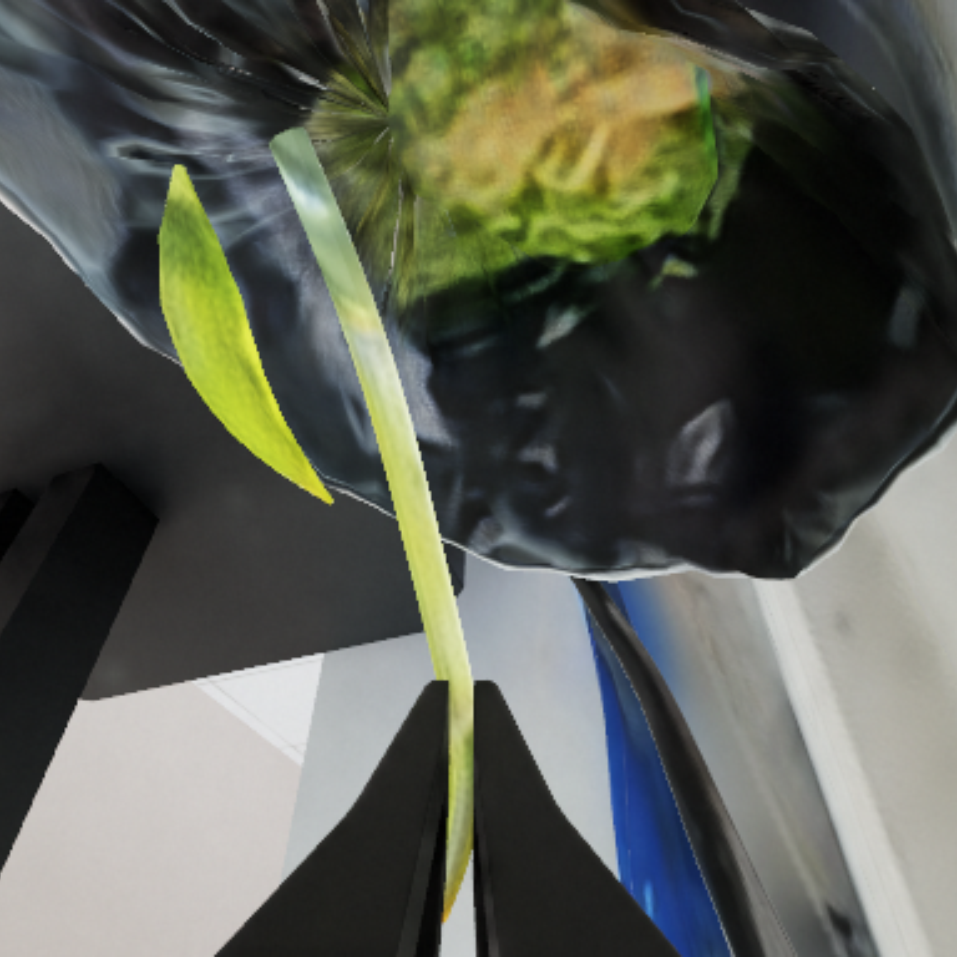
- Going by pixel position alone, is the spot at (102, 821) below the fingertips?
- yes
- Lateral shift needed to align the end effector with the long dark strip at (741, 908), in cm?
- 16.7 centimetres right
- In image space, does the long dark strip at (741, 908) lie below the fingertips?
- yes
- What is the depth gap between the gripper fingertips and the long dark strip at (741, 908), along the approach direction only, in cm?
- 18.9 centimetres
